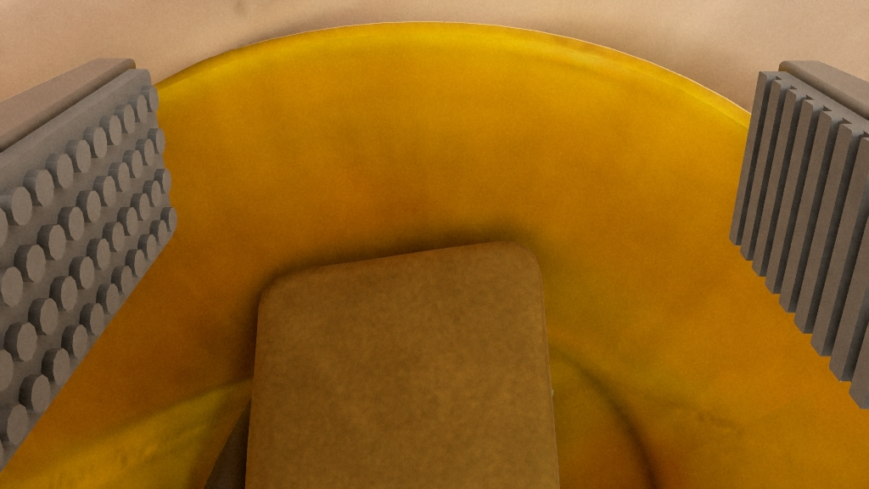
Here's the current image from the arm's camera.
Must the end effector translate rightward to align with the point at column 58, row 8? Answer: no
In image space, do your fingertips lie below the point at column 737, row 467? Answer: no
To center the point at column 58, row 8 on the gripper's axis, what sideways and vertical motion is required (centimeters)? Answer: left 5.7 cm, up 1.4 cm
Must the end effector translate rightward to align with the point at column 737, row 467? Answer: yes
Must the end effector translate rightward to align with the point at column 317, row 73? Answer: no
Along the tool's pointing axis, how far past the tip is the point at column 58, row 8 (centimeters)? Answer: 1.5 cm
